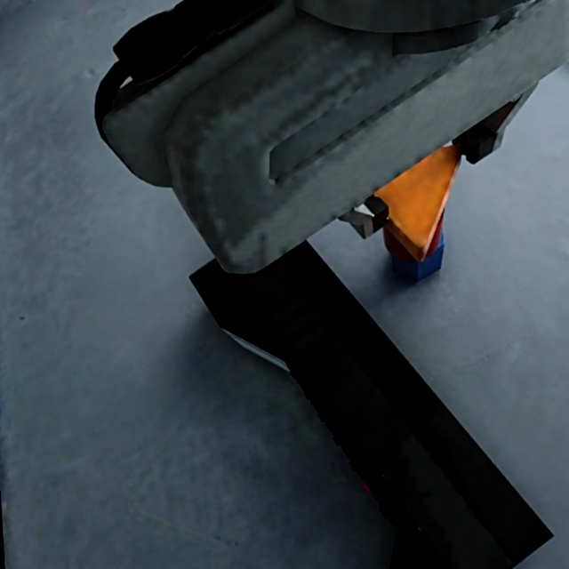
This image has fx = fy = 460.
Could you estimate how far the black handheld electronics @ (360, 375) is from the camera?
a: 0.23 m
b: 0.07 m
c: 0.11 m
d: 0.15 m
a
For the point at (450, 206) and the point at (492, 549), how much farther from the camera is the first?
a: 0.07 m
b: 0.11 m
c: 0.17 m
b
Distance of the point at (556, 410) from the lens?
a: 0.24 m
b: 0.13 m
a
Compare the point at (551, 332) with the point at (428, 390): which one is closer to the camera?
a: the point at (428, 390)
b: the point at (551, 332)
a
